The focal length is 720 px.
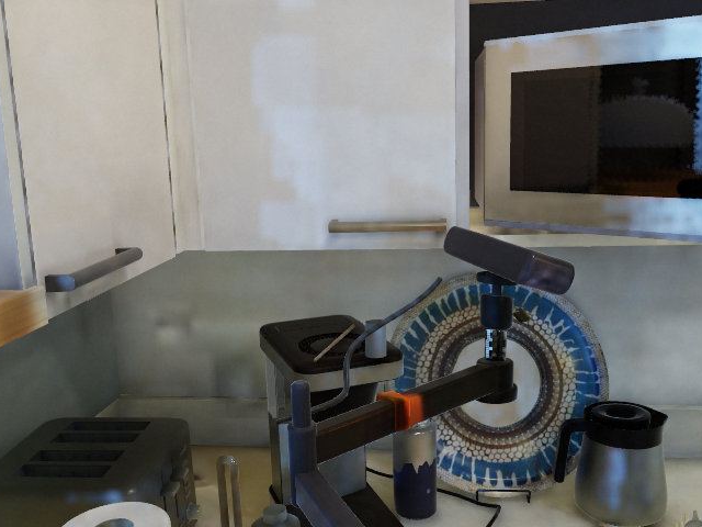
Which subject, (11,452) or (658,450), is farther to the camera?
(658,450)

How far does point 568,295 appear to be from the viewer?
1.442 metres

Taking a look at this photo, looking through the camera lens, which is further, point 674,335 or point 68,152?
point 674,335

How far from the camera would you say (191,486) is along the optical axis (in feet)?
4.037

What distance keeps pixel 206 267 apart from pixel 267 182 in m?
0.490

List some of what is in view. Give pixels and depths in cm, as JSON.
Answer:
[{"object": "water bottle", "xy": [411, 453], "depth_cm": 122.6}, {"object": "paper towel holder", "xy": [235, 509], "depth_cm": 83.3}, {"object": "cabinet door", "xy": [109, 136], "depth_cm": 88.7}, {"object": "jug", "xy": [612, 459], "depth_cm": 119.5}]

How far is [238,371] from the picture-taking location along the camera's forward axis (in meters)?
1.567

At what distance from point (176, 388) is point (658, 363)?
1.018m

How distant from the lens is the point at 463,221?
106.6cm

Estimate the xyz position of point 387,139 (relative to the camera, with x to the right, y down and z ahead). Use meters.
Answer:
(0.054, -0.181, 1.058)

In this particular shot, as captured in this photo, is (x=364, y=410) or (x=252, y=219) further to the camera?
(x=252, y=219)

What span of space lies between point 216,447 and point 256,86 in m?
0.847

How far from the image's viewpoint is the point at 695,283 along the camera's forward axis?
1405 millimetres

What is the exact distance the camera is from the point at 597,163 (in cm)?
94.1

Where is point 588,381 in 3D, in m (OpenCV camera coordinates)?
(0.455, 0.226, 1.379)

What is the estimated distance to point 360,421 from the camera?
1.804ft

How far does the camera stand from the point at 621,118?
2.984 feet

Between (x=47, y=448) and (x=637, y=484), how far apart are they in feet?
3.131
